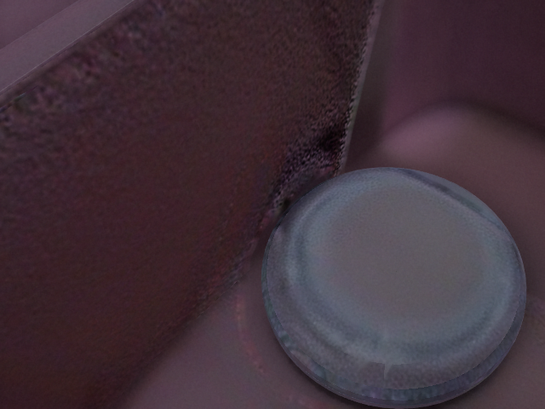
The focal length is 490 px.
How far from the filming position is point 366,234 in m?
0.140

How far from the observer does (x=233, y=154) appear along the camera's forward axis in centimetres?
12.8

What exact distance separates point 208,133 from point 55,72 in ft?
0.131

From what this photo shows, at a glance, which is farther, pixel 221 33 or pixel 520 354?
pixel 520 354

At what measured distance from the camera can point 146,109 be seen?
0.102m

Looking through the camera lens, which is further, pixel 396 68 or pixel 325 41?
pixel 396 68

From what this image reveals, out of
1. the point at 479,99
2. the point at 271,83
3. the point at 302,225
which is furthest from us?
the point at 479,99

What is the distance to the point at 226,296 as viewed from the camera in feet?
0.504

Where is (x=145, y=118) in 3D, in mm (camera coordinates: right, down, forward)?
(-27, -18, 103)

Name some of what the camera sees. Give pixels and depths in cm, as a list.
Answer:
- round compact [390, 245]: 13.7 cm

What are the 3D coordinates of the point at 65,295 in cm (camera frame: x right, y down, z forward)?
(-4.7, 2.1, 11.2)

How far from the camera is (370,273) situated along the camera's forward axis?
0.437 ft

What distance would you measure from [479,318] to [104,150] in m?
0.097

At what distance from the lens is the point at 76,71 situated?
87 millimetres

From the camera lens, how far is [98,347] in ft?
0.418

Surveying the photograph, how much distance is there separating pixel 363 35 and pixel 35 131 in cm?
9.5

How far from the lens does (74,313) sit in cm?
11.6

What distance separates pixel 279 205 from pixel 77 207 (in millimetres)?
67
